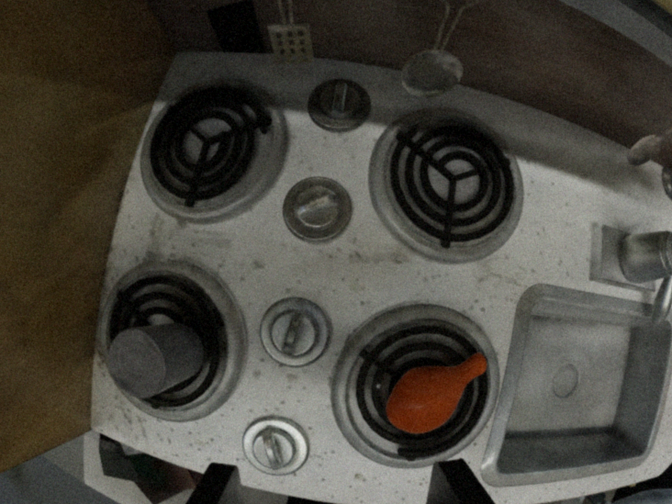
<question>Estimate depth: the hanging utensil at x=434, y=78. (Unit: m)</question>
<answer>0.207</answer>
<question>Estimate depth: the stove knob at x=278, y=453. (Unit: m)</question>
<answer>0.225</answer>
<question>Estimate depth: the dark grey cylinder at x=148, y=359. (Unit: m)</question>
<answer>0.170</answer>
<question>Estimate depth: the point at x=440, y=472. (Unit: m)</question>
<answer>0.065</answer>
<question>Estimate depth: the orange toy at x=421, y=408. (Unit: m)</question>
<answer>0.199</answer>
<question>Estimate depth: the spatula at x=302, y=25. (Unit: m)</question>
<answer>0.175</answer>
